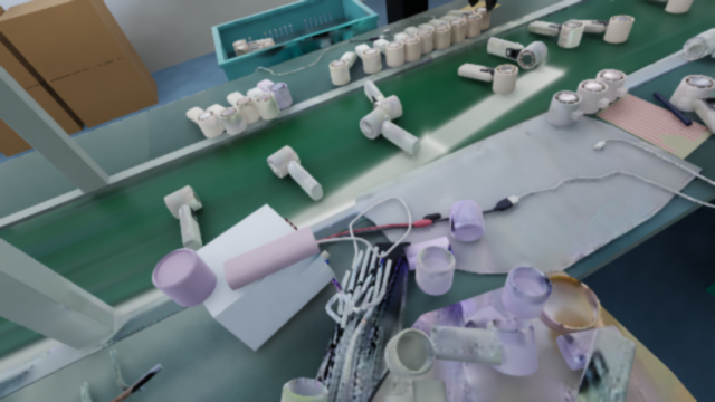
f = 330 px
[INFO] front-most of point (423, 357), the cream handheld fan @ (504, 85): Point (423, 357)
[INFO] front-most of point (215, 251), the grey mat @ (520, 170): Point (215, 251)
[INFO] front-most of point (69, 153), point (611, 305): Point (69, 153)
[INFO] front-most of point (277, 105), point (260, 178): Point (260, 178)
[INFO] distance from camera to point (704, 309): 112.7cm
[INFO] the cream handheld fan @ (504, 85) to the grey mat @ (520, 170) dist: 29.0cm
